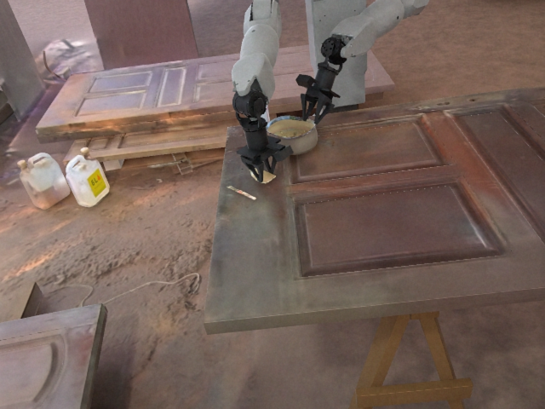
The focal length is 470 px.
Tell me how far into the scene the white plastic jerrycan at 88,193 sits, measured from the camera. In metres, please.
2.56 meters

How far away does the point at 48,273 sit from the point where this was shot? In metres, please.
2.25 meters

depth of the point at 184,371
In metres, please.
1.72 meters

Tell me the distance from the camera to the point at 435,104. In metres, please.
1.51 meters

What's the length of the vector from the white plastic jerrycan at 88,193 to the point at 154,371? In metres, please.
1.20 meters

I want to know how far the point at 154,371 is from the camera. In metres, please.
1.74 meters

